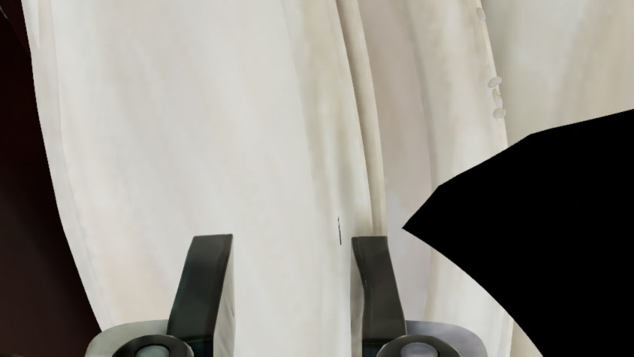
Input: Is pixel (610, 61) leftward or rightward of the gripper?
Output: Right.
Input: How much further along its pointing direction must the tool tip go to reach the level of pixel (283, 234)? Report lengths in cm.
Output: 6.6 cm.
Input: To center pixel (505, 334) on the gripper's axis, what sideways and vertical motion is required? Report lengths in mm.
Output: 42 mm to the right / 21 mm down.
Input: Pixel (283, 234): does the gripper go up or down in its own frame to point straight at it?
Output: Down.
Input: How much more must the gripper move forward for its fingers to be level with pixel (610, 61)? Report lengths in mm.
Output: 45 mm.
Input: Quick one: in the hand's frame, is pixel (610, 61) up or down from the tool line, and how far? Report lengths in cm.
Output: 2.8 cm up.
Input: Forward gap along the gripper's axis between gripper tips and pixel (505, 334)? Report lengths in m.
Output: 0.018 m.
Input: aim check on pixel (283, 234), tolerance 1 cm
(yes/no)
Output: No.
